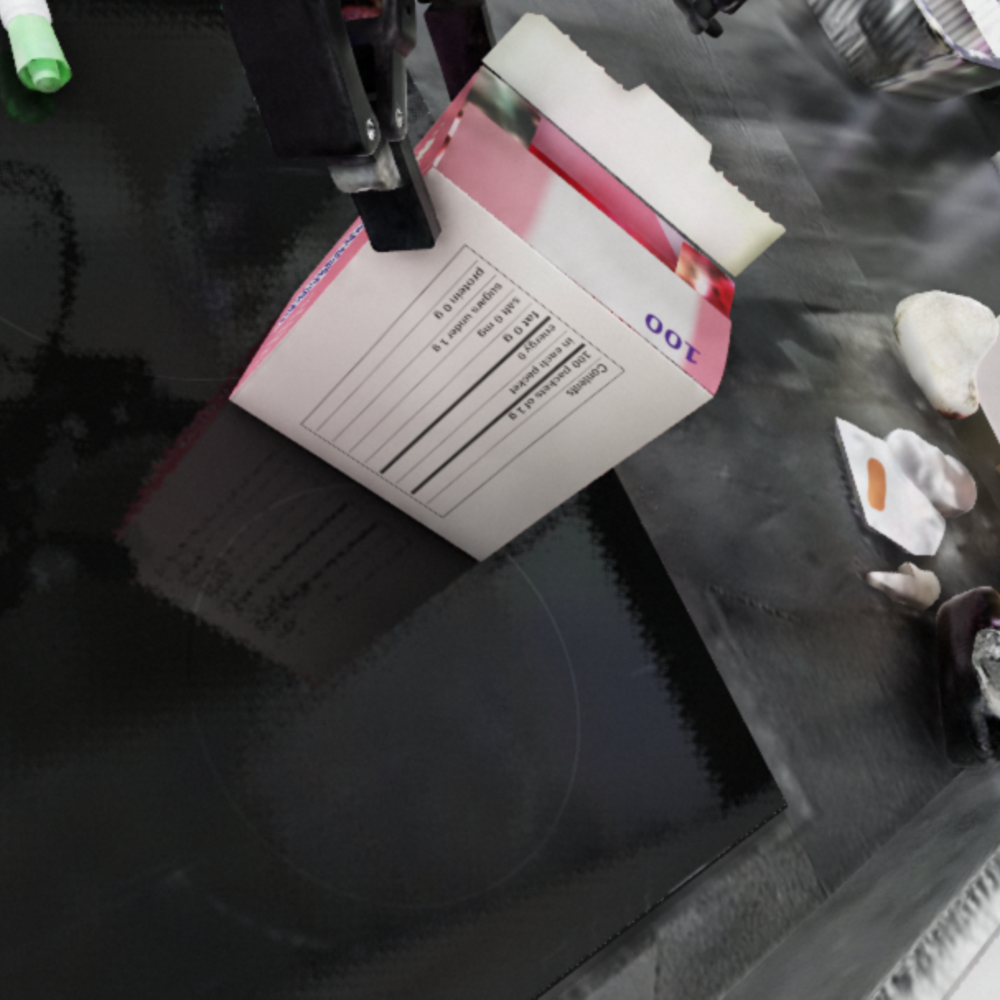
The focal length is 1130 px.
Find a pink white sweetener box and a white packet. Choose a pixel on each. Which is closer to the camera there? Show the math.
Pink white sweetener box: at (575, 303), depth ~ 37.5 cm
White packet: at (915, 501), depth ~ 74.6 cm
Depths: 37.5 < 74.6
Closer: pink white sweetener box
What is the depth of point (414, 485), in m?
0.456
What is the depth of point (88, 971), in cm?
32.0
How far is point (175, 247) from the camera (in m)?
0.457
